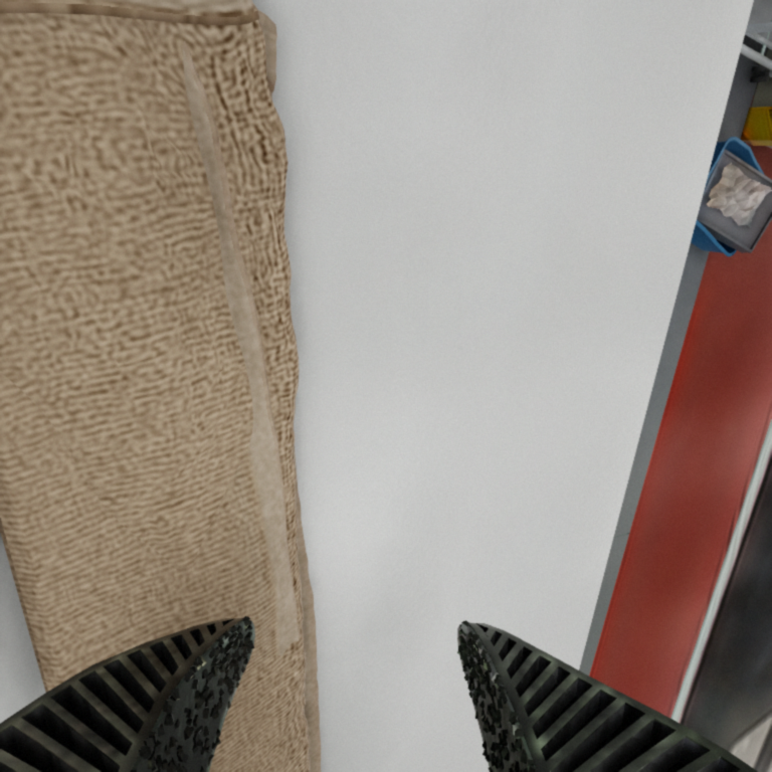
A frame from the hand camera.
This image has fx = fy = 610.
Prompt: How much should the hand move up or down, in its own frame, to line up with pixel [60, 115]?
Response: 8.8 centimetres up

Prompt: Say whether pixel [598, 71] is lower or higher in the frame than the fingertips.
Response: higher

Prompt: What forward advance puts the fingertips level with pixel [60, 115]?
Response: 5.0 centimetres

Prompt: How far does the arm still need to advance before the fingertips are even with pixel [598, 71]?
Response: 17.5 centimetres

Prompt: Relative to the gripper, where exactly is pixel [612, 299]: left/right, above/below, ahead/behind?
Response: 11.2 centimetres to the right, 1.5 centimetres up, 19.1 centimetres forward

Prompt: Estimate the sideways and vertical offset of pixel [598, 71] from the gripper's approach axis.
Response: 8.9 centimetres to the right, 10.9 centimetres up

